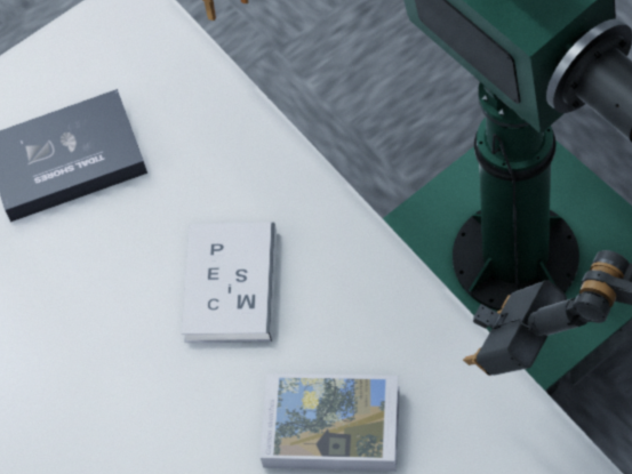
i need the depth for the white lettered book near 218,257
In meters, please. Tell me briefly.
Approximately 3.13 meters.

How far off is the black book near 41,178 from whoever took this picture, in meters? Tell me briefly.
Maybe 3.23 meters.

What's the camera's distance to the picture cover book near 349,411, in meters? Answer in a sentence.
The depth is 2.95 meters.

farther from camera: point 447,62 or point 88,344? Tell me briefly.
Point 447,62, I'd say.

